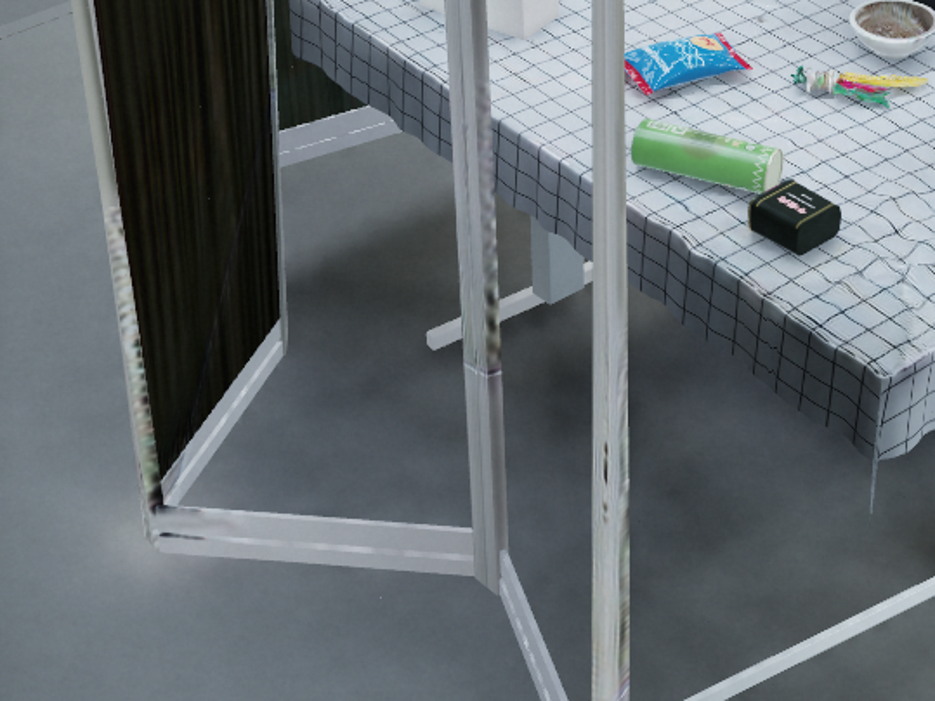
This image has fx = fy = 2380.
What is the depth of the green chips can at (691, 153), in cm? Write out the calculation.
True size ≈ 20.6 cm
Opposite edges: (636, 141), (782, 174)
Size in the image = √((782 − 636)² + (174 − 141)²) = 150 px
Distance from the camera = focal length × true size / size in the image = 2380 × 20.6 / 150 = 326.9 cm
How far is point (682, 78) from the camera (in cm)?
349.0
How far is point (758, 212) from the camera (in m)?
3.159
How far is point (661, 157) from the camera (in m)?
3.288
